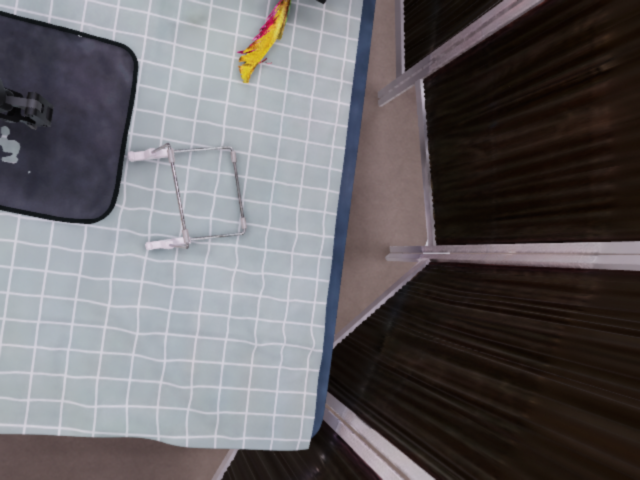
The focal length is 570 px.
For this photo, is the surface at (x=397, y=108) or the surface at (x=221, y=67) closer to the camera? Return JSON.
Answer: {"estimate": "surface at (x=221, y=67)"}
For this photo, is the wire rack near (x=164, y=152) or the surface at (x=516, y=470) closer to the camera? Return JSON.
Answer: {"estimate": "surface at (x=516, y=470)"}
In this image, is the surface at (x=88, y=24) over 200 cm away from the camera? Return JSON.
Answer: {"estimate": false}
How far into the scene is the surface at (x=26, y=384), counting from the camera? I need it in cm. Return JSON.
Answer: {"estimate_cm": 85.1}
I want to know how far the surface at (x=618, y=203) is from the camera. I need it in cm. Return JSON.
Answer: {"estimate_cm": 93.0}
